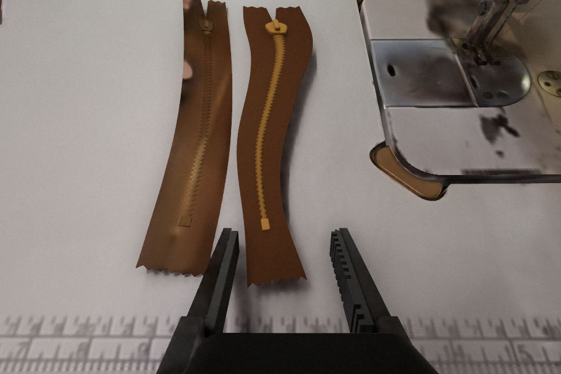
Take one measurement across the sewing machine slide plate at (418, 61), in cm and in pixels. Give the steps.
True size ≈ 5.8 cm
Edges: (376, 74), (463, 72)
Apparent size = √((463 − 376)² + (74 − 72)²) = 87 px
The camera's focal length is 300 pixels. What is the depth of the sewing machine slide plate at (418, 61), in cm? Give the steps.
Distance = focal length × true size / apparent size = 300 × 5.8 / 87 = 20.0 cm
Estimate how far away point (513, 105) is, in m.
0.186
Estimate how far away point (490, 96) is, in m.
0.189
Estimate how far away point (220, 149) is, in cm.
17.0
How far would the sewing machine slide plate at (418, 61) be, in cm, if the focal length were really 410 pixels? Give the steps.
Distance = focal length × true size / apparent size = 410 × 5.8 / 87 = 27.3 cm
